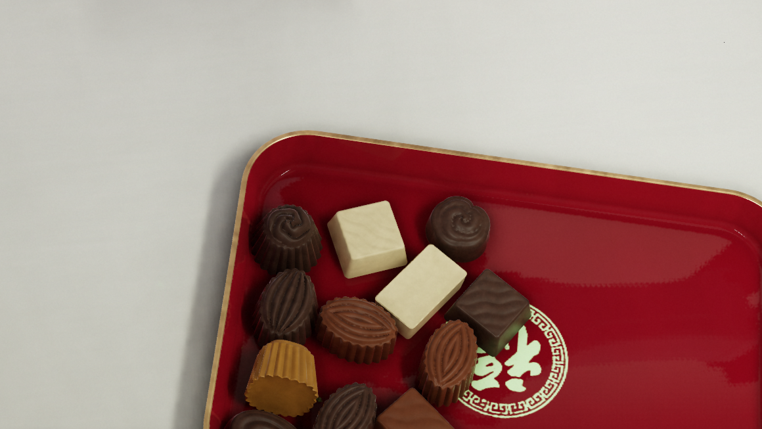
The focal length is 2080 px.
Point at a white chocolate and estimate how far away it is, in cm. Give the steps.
Position in the image: (360, 242)
Edge pixels: (358, 206), (375, 272)
Span in pixels = √((375 - 358)² + (272 - 206)²) = 68 px
Real span ≈ 2.9 cm
Depth = focal length × real span / span in pixels = 2080 × 2.9 / 68 = 88.7 cm
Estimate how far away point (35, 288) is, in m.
0.874
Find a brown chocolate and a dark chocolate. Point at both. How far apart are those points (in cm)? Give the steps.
Brown chocolate: at (366, 341), depth ≈ 85.5 cm
Dark chocolate: at (456, 225), depth ≈ 88.9 cm
Offset across the image ≈ 6.0 cm
Depth offset = 88.9 - 85.5 = 3.4 cm
Straight-line distance = √(offset across the image² + depth offset²) = √(6.0² + 3.4²) = 6.9 cm
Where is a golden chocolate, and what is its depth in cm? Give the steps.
Position in the image: (296, 386)
Edge pixels: (253, 368), (317, 389)
Span in pixels = √((317 - 253)² + (389 - 368)²) = 67 px
Real span ≈ 2.8 cm
Depth = focal length × real span / span in pixels = 2080 × 2.8 / 67 = 86.9 cm
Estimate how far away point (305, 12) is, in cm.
95.9
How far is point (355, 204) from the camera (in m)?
0.907
